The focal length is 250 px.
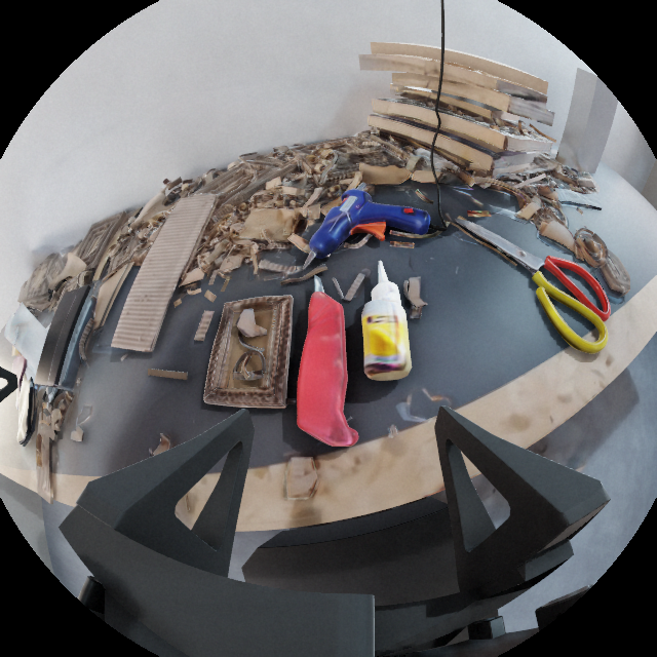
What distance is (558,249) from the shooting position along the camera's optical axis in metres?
0.224

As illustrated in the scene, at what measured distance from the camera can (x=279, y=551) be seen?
439mm

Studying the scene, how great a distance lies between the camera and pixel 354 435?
0.150 metres

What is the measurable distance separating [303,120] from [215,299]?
44.5 centimetres

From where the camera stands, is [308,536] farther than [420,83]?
Yes

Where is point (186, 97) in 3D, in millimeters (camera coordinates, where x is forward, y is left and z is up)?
(290, 276, 449)

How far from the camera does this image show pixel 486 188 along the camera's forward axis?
0.990ft

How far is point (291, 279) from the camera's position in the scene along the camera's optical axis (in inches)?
9.41

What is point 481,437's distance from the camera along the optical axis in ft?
0.214

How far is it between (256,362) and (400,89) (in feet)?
1.571

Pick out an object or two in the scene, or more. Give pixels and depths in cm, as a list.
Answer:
- dark rectangular slab [48,370]: 19.2 cm

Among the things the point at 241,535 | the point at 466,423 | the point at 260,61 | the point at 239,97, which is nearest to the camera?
the point at 466,423

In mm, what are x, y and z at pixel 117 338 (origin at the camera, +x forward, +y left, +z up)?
(221, 242, -11)

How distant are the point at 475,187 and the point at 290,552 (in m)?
0.828

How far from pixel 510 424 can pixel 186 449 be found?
0.661ft

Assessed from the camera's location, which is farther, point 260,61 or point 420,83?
point 260,61

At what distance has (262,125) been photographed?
398 mm

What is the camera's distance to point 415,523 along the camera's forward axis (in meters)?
0.443
